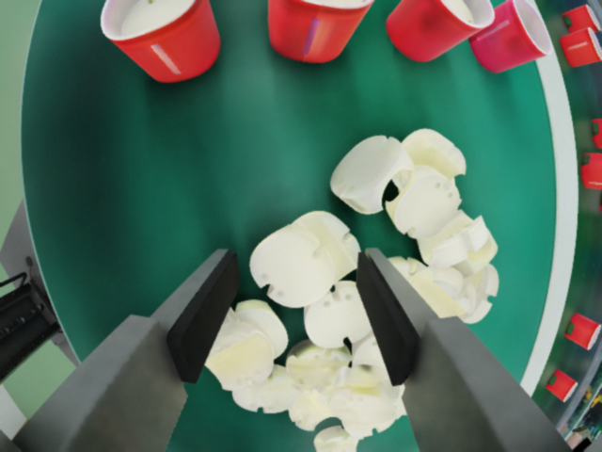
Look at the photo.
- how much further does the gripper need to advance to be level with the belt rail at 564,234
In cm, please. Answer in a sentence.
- Ignoring sideways offset, the belt rail at 564,234 is ahead of the fingertips along the gripper's pointing direction by 3.4 cm.
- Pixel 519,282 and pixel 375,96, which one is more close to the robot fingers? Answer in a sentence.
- Of pixel 519,282 and pixel 375,96, the fingers are closer to pixel 375,96.
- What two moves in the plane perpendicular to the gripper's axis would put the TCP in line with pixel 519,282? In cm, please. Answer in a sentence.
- To center pixel 519,282 on the tool axis, the gripper moves 13.3 cm right and 2.8 cm down.
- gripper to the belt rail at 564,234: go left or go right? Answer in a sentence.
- To line up with the belt rail at 564,234, the gripper must shift right.
